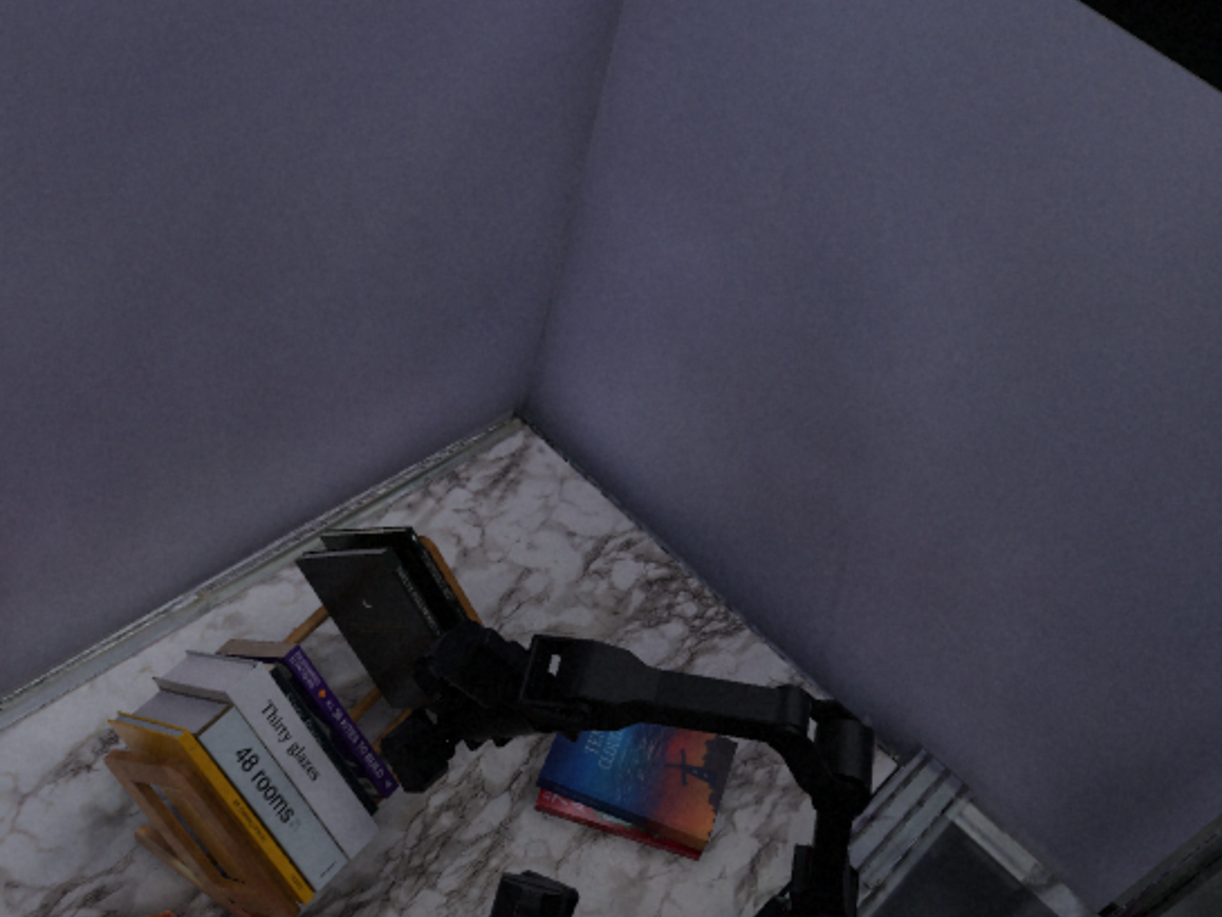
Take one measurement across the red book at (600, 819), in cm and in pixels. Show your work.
True size ≈ 19.9 cm
Edge pixels: (538, 799), (701, 853)
Size in the image = √((701 − 538)² + (853 − 799)²) = 172 px
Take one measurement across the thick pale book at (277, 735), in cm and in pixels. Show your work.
True size ≈ 26.2 cm
Edge pixels: (186, 652), (379, 829)
Size in the image = √((379 − 186)² + (829 − 652)²) = 262 px
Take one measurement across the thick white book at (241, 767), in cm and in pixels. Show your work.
True size ≈ 25.4 cm
Edge pixels: (159, 686), (342, 867)
Size in the image = √((342 − 159)² + (867 − 686)²) = 257 px
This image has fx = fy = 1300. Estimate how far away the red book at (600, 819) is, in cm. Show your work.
Distance from the camera = focal length × true size / size in the image = 1300 × 19.9 / 172 = 150.4 cm
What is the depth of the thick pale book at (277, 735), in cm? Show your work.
Distance from the camera = focal length × true size / size in the image = 1300 × 26.2 / 262 = 130.0 cm
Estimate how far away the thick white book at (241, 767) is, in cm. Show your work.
Distance from the camera = focal length × true size / size in the image = 1300 × 25.4 / 257 = 128.5 cm
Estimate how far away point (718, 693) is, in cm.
116.6
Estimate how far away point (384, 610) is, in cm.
139.4
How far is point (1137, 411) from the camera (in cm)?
127.0
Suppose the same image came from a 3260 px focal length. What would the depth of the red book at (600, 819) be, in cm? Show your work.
Distance from the camera = focal length × true size / size in the image = 3260 × 19.9 / 172 = 377.2 cm
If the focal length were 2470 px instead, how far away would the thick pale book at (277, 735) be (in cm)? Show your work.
Distance from the camera = focal length × true size / size in the image = 2470 × 26.2 / 262 = 247.0 cm
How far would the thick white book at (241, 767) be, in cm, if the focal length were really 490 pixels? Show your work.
Distance from the camera = focal length × true size / size in the image = 490 × 25.4 / 257 = 48.4 cm
